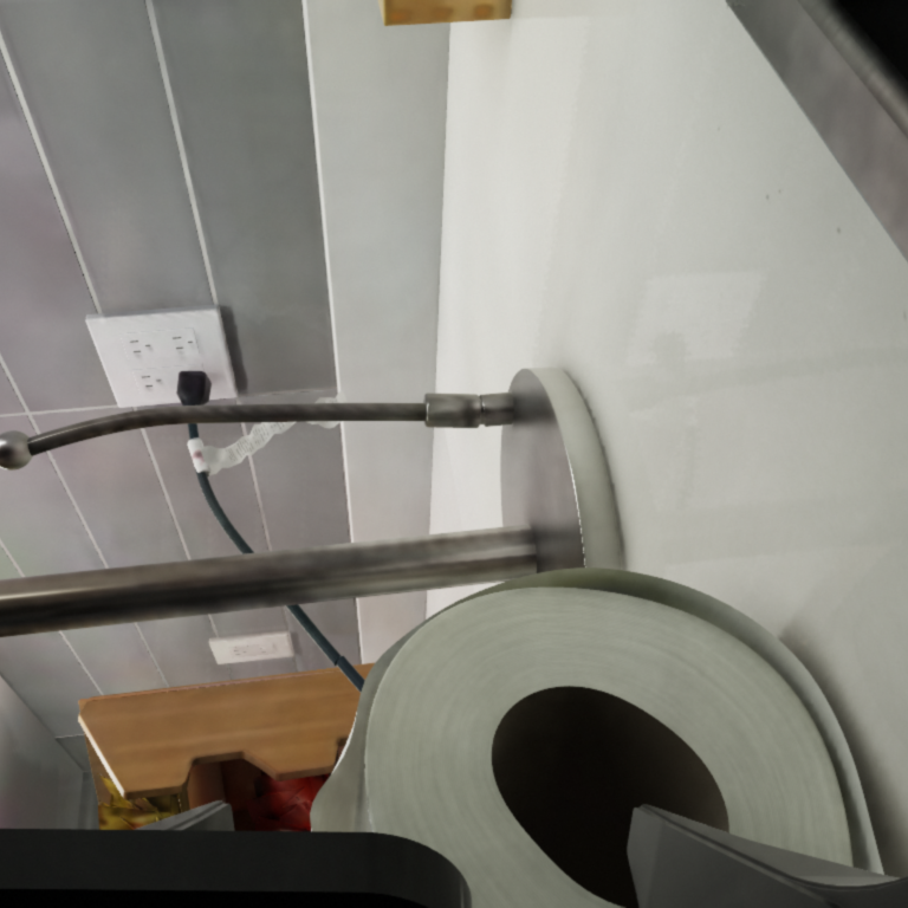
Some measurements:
### How far across, left or right, is the silver paper towel holder near (581,507) from the jaws?
I'd say 56mm right.

### Sighting down the gripper, is point (822,789) within 40mm of that line? Yes or no?
No

### how far up or down should you move the gripper, in its own frame, to line up on point (822,298)?
73mm up in the tool frame.

### Does the direction the gripper faces take it within 50mm of point (304,564)? Yes or no?
No

### What's the sideways correction so the jaws line up with point (822,298)?
80mm right to line up with point (822,298).

### Estimate how much forward motion is left before the fingertips draw even with point (304,564).
About 218mm.

